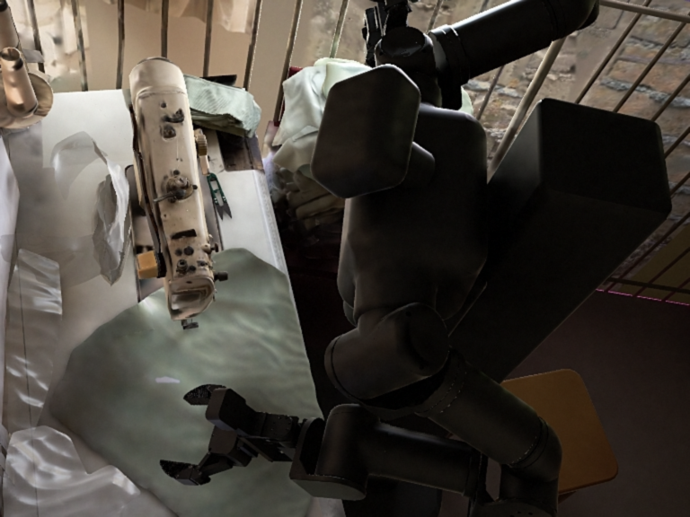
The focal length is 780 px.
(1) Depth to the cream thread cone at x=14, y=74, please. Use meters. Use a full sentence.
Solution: The scene depth at the cream thread cone at x=14, y=74 is 1.29 meters.
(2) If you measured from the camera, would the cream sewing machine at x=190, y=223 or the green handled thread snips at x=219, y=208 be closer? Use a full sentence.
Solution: Between the green handled thread snips at x=219, y=208 and the cream sewing machine at x=190, y=223, the nearer to the camera turns out to be the cream sewing machine.
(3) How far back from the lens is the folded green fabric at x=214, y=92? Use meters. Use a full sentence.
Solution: Looking through the camera, the folded green fabric at x=214, y=92 is about 1.80 meters away.
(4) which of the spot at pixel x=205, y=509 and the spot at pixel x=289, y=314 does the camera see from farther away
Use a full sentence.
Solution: Looking at the spot at pixel x=205, y=509 and the spot at pixel x=289, y=314, the one further back is the spot at pixel x=289, y=314.
